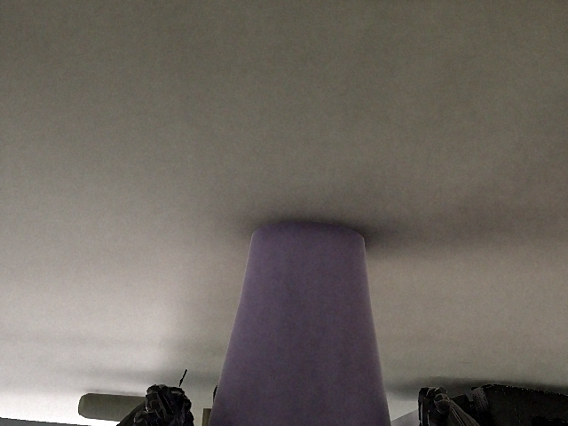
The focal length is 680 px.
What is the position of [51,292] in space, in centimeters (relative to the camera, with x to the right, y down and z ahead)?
(-5.2, 1.8, 15.1)

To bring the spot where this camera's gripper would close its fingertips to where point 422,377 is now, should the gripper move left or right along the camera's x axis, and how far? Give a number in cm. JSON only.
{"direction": "right", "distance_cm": 5.0}

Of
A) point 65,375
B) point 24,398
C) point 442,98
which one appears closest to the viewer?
point 442,98

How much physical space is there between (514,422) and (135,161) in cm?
22.3

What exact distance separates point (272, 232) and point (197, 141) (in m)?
0.027

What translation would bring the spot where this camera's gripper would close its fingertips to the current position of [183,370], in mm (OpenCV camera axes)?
(-44, 34, 183)

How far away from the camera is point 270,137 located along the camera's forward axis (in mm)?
72

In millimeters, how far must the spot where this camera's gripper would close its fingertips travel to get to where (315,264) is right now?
24

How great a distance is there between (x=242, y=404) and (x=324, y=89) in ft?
0.147

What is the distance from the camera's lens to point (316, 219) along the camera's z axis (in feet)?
0.316

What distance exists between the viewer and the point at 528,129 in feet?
0.221

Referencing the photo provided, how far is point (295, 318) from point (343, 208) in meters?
0.016

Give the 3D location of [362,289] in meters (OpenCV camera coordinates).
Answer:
(0.011, 0.011, 0.097)

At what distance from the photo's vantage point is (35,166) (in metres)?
0.083

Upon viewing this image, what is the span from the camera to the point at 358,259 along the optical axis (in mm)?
98

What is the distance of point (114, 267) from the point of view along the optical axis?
12.8 cm

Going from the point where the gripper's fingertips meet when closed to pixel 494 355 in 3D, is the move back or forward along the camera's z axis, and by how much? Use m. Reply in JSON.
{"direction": "forward", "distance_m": 0.104}

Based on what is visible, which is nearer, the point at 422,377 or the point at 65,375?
the point at 422,377

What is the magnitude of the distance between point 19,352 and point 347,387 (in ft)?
0.657

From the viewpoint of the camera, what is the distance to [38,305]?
0.546 ft

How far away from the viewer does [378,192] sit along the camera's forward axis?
8.5 centimetres

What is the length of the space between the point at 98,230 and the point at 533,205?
2.51 inches

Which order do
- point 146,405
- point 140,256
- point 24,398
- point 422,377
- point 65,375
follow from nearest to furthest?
1. point 146,405
2. point 140,256
3. point 422,377
4. point 65,375
5. point 24,398

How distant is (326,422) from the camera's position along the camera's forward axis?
0.277 feet

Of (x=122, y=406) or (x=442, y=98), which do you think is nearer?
(x=442, y=98)

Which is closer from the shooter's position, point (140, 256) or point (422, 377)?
point (140, 256)

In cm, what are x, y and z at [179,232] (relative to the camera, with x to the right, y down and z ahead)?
(-1.6, 0.3, 10.5)
